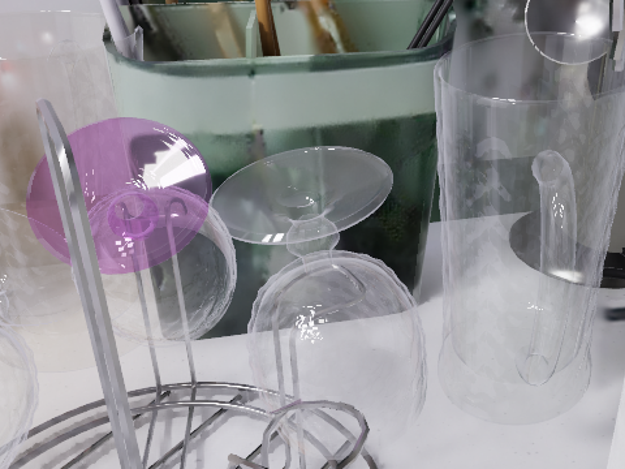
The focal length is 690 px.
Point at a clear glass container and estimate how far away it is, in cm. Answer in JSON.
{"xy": [538, 171], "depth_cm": 22.2}
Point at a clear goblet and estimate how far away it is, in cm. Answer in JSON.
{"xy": [317, 312], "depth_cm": 20.1}
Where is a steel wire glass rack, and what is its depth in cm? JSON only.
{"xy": [99, 318], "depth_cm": 15.6}
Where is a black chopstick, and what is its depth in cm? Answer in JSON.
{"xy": [431, 33], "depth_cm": 31.4}
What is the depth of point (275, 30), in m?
0.298
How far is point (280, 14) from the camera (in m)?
0.302
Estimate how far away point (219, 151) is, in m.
0.287
